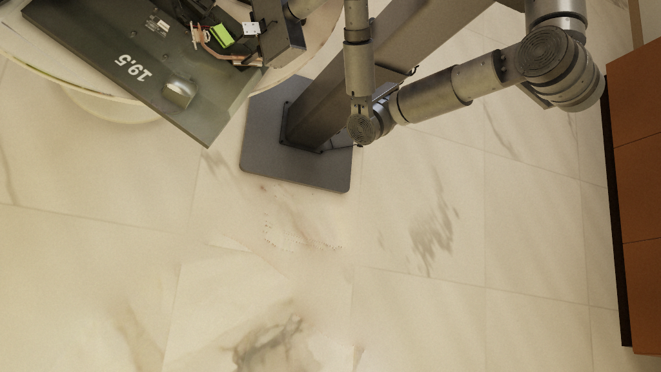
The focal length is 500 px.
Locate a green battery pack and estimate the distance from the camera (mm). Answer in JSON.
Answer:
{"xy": [220, 28], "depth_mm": 1125}

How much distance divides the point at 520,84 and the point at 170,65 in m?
0.691

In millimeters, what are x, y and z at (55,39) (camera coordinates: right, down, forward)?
(-544, -289, 994)

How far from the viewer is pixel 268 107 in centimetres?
209.0

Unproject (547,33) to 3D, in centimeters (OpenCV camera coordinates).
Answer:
(36.0, -25.4, 83.6)

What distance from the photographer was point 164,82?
104.6cm

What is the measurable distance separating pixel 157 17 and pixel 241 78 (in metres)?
0.210

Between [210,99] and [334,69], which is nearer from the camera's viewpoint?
[210,99]

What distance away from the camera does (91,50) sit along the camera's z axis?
1001 millimetres

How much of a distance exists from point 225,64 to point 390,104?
0.371 m

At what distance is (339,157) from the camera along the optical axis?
217.7cm

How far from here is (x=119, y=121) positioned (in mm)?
1822

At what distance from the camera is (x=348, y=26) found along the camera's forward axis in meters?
0.945

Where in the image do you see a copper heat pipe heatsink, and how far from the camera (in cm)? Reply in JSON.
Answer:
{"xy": [196, 35], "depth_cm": 107.9}

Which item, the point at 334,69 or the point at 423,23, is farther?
the point at 334,69

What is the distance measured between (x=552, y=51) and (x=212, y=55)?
26.56 inches

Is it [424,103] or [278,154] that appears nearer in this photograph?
[424,103]

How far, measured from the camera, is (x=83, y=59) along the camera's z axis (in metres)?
1.005

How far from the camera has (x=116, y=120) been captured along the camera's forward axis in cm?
181.8
